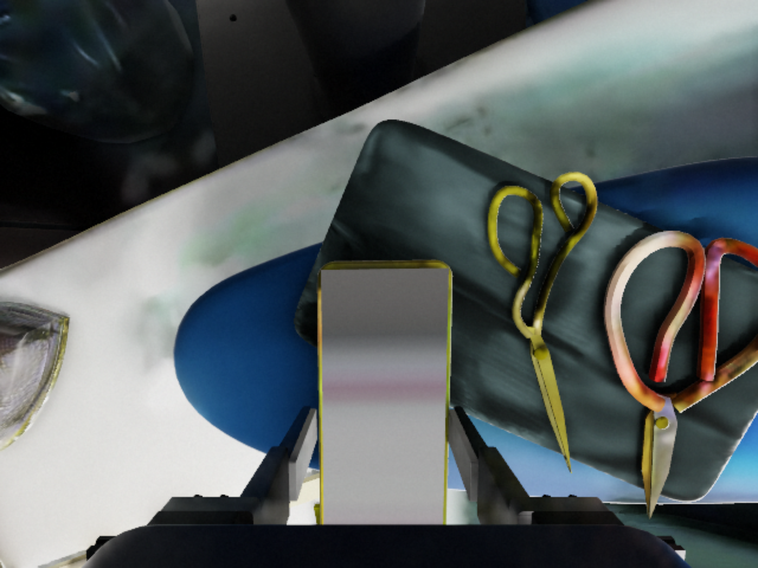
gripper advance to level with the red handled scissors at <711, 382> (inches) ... 0.9
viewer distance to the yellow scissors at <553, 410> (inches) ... 8.9
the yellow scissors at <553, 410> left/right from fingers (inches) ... 4.2 to the right
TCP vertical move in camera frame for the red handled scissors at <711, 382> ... up
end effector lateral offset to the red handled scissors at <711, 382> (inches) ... 7.6 to the right
